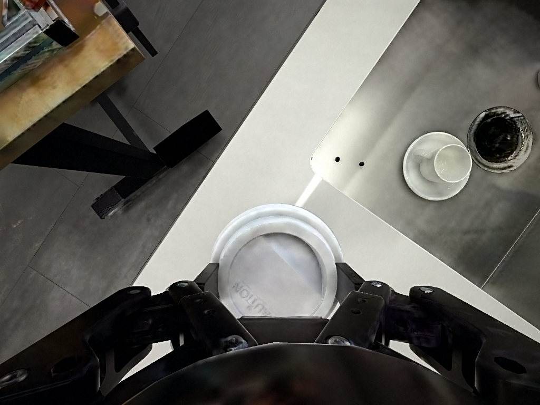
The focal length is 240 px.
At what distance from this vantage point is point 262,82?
1117 mm

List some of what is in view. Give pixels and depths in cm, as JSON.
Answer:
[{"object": "white teacup", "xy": [445, 160], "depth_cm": 42.6}]

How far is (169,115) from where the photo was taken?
1.123m

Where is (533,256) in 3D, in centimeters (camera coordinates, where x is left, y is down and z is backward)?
(-44.8, 9.2, -40.5)

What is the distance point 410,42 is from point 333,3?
25.7 cm

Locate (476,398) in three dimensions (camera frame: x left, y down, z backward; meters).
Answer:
(-0.024, 0.022, -0.027)

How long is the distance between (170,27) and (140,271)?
115.7cm

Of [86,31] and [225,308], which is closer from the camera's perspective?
[225,308]

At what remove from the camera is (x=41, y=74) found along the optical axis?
400 mm

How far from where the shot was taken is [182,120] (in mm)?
1124

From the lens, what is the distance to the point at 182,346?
0.068m

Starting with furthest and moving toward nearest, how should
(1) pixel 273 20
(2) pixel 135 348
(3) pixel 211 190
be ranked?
1. (1) pixel 273 20
2. (3) pixel 211 190
3. (2) pixel 135 348

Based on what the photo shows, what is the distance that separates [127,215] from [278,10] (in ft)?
3.914

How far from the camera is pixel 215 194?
0.272m

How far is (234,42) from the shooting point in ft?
3.637

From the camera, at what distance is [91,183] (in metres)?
1.136

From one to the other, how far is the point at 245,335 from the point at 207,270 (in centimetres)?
7.9

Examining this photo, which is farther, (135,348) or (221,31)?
(221,31)
